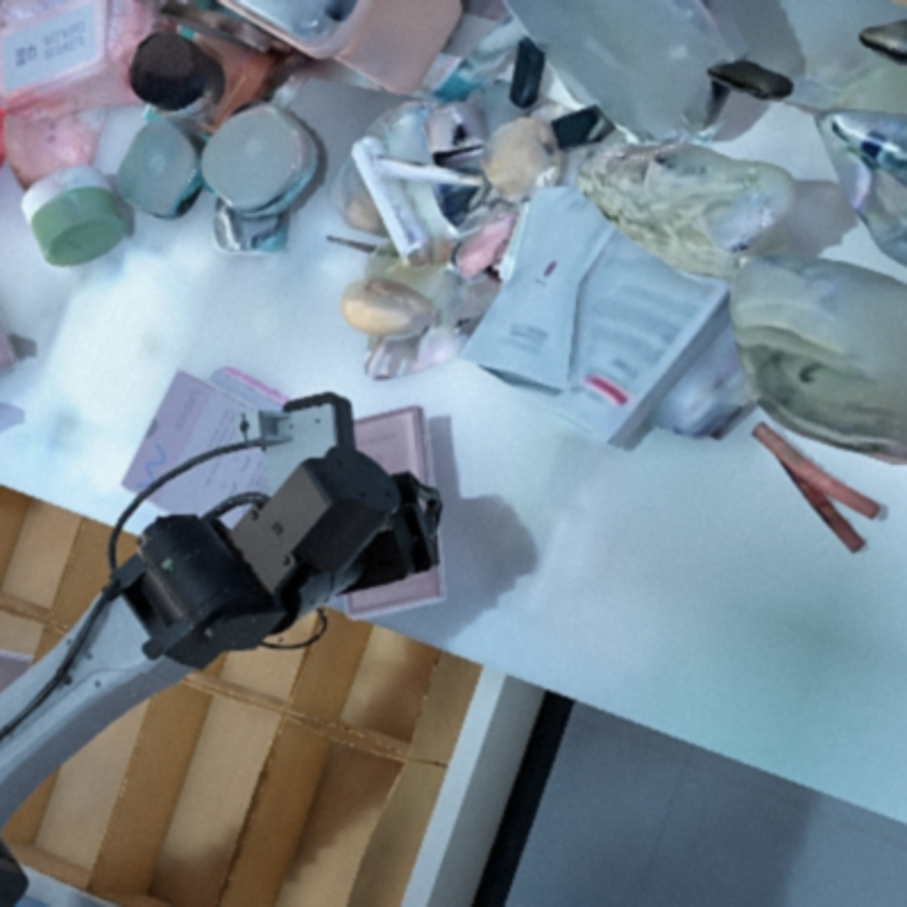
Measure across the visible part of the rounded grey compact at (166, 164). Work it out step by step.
Actual span ≈ 7.1 cm
Opposite edges: (143, 212), (185, 127)
Apparent span = √((185 - 143)² + (212 - 127)²) = 95 px
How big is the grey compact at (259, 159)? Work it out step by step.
Actual span ≈ 7.7 cm
Opposite edges: (222, 197), (296, 122)
Apparent span = √((296 - 222)² + (197 - 122)²) = 105 px
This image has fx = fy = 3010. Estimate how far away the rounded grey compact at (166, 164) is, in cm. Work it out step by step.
Distance = focal length × actual span / apparent span = 3010 × 7.1 / 95 = 225.0 cm
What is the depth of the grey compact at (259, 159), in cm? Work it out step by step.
Distance = focal length × actual span / apparent span = 3010 × 7.7 / 105 = 220.7 cm
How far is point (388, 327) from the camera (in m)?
2.134
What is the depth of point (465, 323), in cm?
214.0
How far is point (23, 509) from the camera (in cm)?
244.4
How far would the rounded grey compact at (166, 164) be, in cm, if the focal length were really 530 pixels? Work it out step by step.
Distance = focal length × actual span / apparent span = 530 × 7.1 / 95 = 39.6 cm
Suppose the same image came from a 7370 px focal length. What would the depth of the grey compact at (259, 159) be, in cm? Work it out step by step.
Distance = focal length × actual span / apparent span = 7370 × 7.7 / 105 = 540.5 cm
